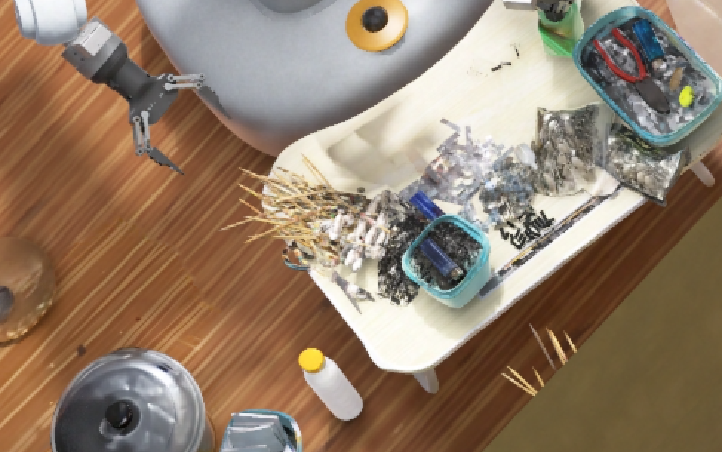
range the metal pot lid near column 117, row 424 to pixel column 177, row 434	0.3 feet
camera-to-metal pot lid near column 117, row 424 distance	14.3 feet
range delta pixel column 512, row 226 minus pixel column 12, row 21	-2.3 feet
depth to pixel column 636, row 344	11.2 feet
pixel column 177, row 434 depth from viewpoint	14.4 feet
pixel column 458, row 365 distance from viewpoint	14.7 feet
